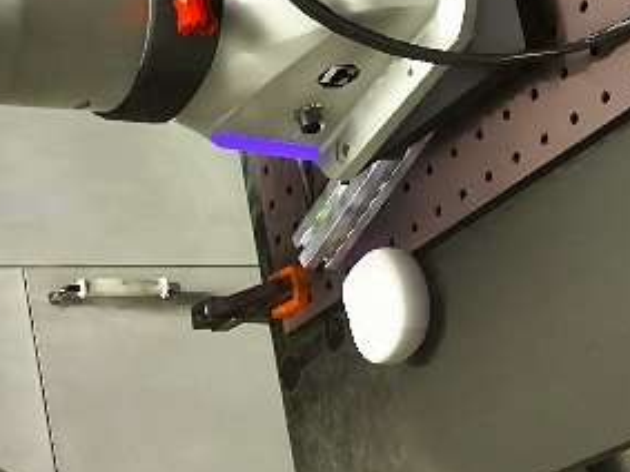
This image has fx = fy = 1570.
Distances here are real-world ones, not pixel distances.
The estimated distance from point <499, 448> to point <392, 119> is 19.3 centimetres.
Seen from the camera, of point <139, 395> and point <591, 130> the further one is point <139, 395>.
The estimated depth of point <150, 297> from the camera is 164.5 centimetres.
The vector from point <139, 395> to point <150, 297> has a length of 11.1 centimetres.
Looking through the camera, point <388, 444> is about 95.8 centimetres away.
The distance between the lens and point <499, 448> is 86.3 centimetres.
